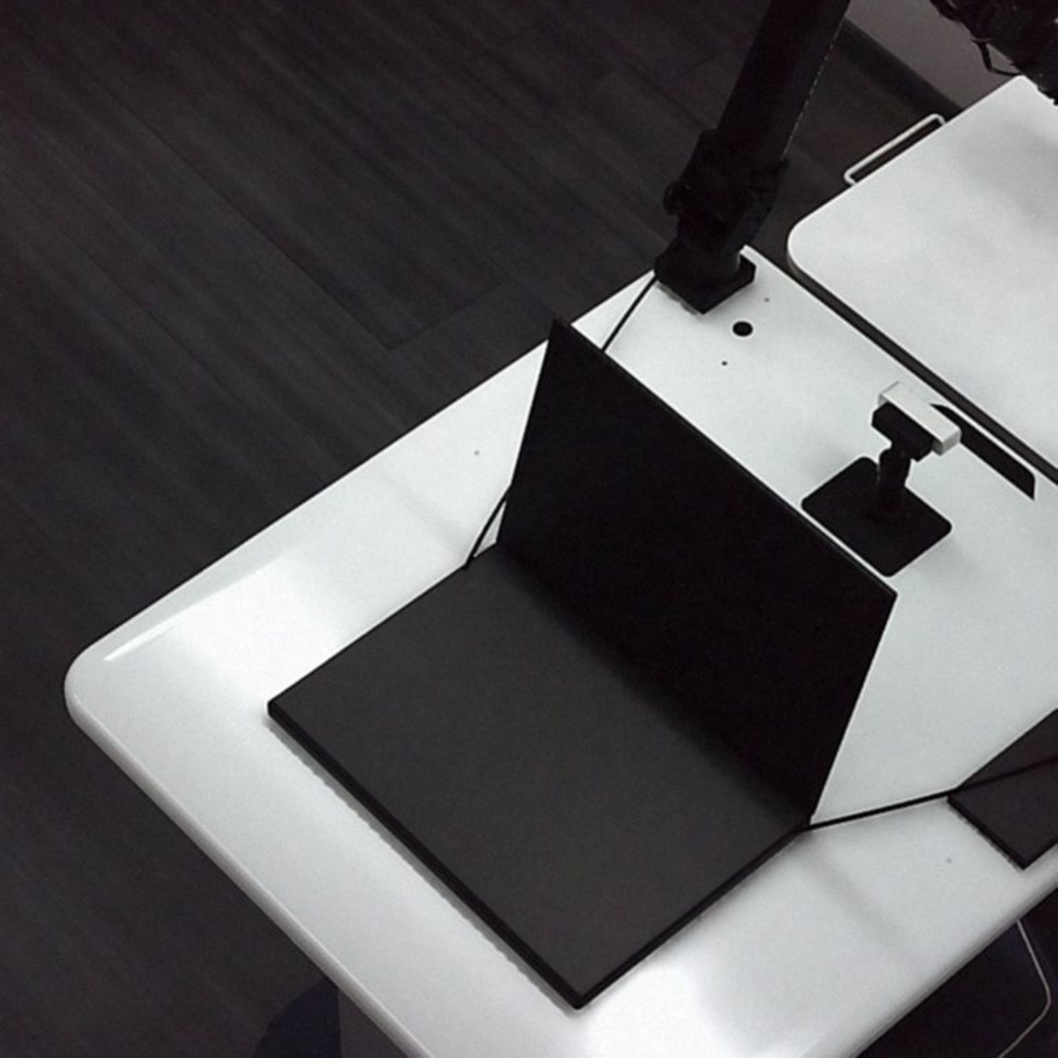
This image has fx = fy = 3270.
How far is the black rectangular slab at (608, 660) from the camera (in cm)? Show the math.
Physical span ≈ 40.7 cm
Edges: (433, 873), (758, 478)
Span in the image = √((758 − 433)² + (873 − 478)²) = 512 px
Distance from the camera = focal length × physical span / span in the image = 3270 × 40.7 / 512 = 259.9 cm
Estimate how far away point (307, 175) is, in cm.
415.2
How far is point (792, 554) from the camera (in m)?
2.530
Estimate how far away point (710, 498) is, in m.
2.577
